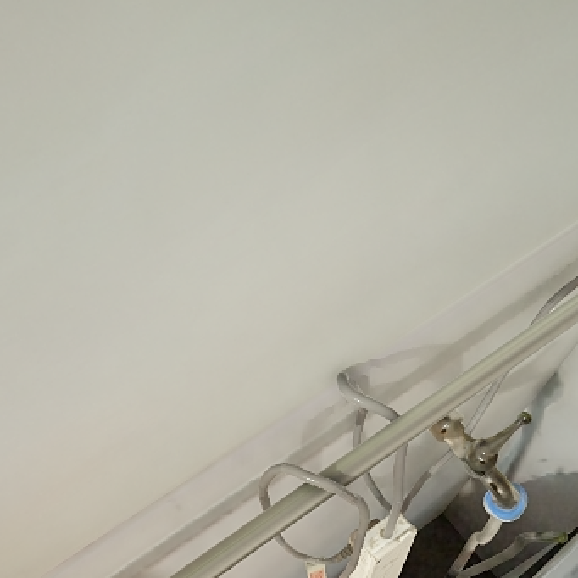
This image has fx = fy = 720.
I need the actual distance from the metallic tap @ (472, 458) to the grey cable @ (297, 470), not the on-screen one.
My estimate is 31.2 centimeters.
Looking at this photo, what's the depth of the metallic tap @ (472, 458)?
Depth: 67.4 centimeters.
Could you tell me how far apart the point at (517, 341) and the point at (553, 558) really are?
It comes to 63.2 centimeters.
Check whether the distance from the camera to the long grey electrical cord @ (548, 307) is below 30 centimeters. (Y/N)
N.
